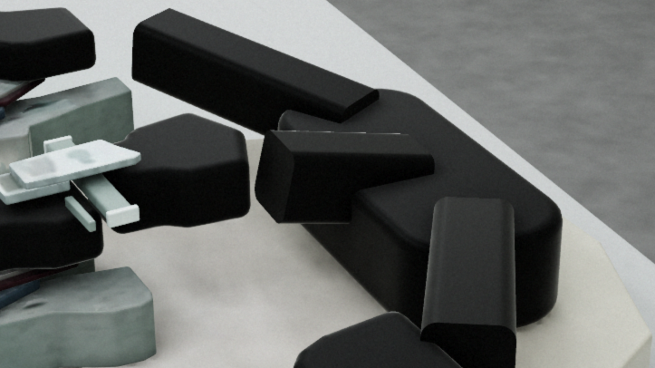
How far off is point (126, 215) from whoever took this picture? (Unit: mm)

422 millimetres

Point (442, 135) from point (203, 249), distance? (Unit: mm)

81 millimetres

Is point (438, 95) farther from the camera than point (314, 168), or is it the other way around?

point (438, 95)

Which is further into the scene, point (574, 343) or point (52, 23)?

point (52, 23)

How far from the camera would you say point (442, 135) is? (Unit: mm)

492 millimetres

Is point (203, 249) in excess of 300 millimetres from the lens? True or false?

true

